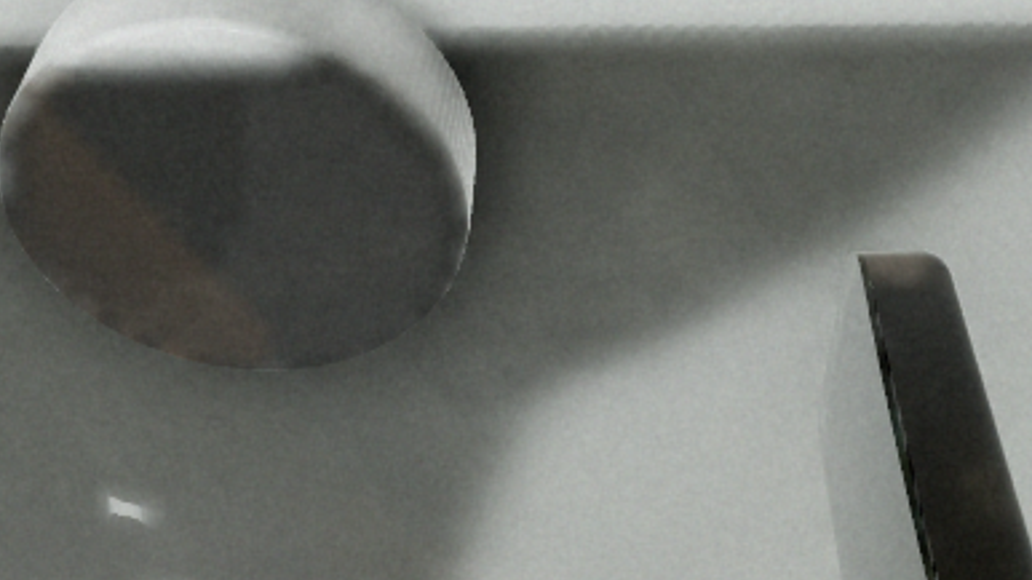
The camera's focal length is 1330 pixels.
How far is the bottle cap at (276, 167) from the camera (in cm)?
10.7
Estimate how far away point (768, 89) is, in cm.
12.0
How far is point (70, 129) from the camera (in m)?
0.109
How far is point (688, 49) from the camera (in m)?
0.117
